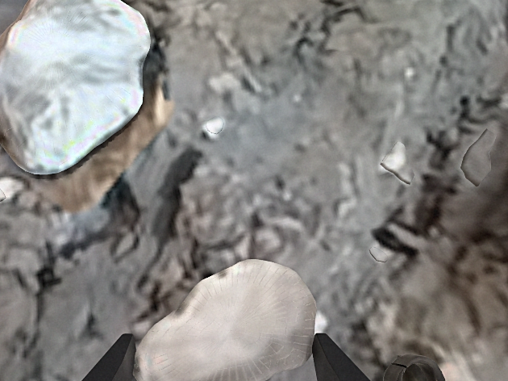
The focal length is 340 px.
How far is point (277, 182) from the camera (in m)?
0.224
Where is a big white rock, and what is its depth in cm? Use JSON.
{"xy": [85, 73], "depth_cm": 20.8}
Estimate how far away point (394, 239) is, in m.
0.239
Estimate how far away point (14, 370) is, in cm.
19.8
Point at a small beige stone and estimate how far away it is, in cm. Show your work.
Location: (200, 356)
Endpoints: (133, 370), (312, 296)
Apparent size = √((312 − 133)² + (370 − 296)²) = 194 px
True size ≈ 7.8 cm
Distance = focal length × true size / apparent size = 340 × 7.8 / 194 = 13.7 cm
